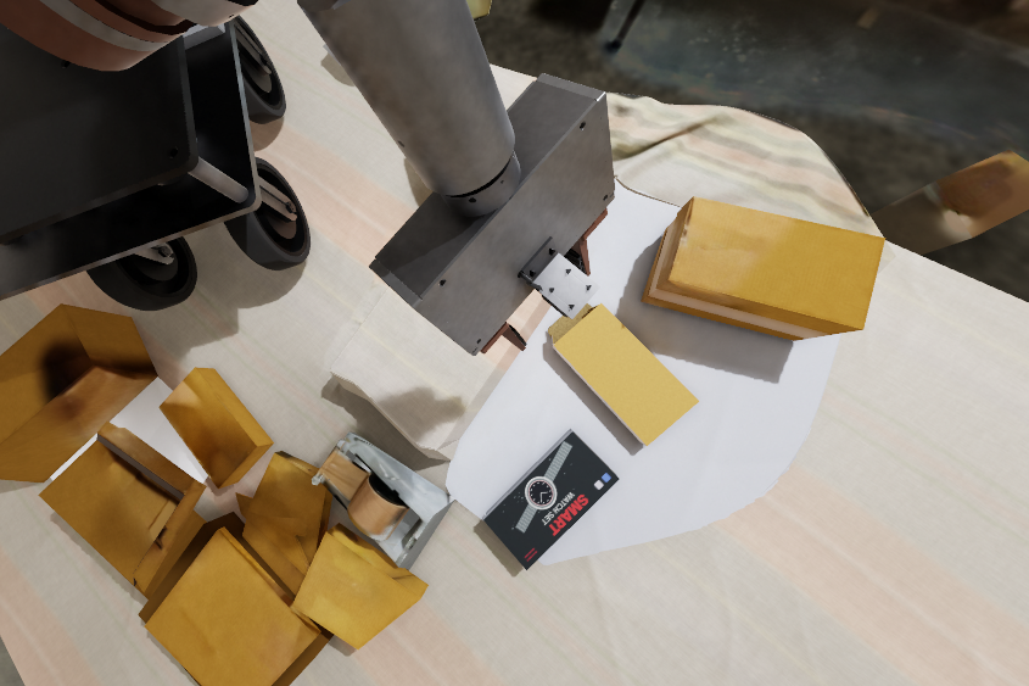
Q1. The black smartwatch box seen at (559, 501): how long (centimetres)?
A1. 18.8cm

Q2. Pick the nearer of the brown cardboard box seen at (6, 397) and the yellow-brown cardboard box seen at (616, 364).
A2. The yellow-brown cardboard box

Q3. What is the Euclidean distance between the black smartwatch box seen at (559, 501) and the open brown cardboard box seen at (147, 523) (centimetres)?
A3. 63.5cm

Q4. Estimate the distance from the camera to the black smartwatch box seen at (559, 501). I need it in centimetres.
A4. 58.6cm

